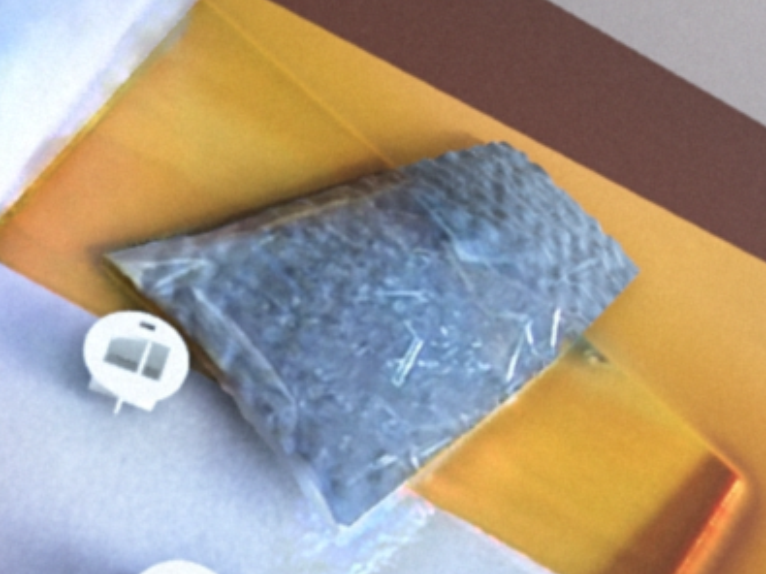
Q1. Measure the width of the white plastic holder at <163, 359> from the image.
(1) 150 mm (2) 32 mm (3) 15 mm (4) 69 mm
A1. 2

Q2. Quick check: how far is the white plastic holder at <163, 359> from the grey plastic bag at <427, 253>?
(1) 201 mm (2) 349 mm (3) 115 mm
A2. 3

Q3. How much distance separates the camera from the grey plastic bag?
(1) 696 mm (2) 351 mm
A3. 2

